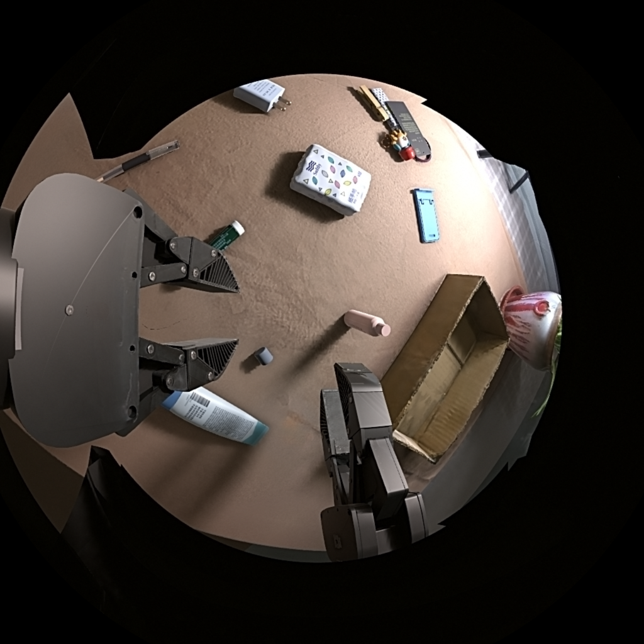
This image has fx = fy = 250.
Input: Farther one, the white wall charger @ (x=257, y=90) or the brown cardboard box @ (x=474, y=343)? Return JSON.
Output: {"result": "brown cardboard box"}
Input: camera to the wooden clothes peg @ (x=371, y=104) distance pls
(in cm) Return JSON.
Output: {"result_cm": 25.1}
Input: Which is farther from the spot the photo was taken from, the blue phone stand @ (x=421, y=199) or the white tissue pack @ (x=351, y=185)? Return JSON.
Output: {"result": "blue phone stand"}
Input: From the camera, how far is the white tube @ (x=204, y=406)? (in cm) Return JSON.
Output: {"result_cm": 23.0}
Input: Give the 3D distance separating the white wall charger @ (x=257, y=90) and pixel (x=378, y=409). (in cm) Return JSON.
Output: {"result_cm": 33.3}
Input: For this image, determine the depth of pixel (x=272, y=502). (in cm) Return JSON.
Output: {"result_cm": 32.2}
